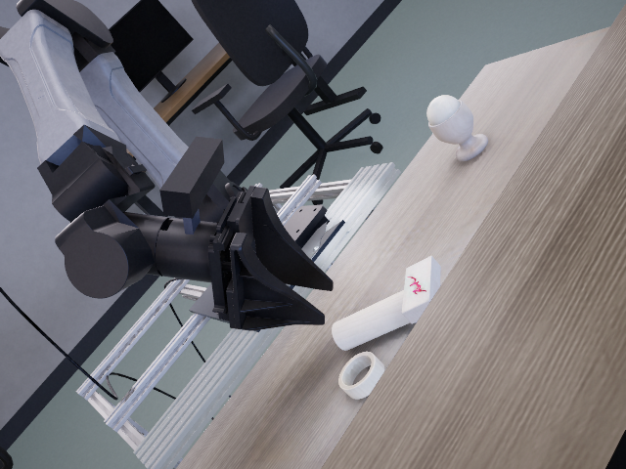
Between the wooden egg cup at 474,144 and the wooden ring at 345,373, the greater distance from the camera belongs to the wooden egg cup.
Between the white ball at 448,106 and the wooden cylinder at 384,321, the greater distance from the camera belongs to the white ball.
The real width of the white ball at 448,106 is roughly 3.8 centimeters.
